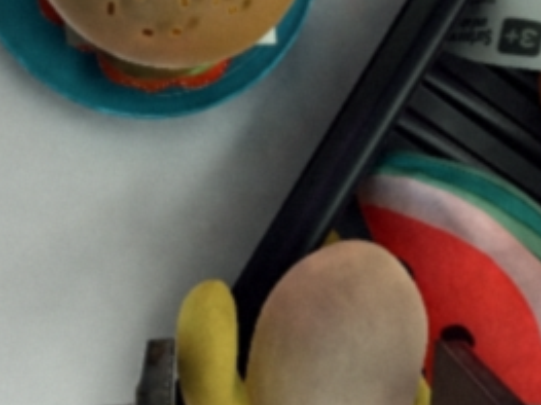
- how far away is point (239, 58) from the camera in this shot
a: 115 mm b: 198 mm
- b
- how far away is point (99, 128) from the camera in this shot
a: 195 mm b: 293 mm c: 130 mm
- a
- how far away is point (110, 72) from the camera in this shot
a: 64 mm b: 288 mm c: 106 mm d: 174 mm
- d
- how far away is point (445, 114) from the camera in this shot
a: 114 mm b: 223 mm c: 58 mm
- b
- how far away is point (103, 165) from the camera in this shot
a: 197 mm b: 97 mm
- a
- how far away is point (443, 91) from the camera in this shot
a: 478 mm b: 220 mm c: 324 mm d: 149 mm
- b
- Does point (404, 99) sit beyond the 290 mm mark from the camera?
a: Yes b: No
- b
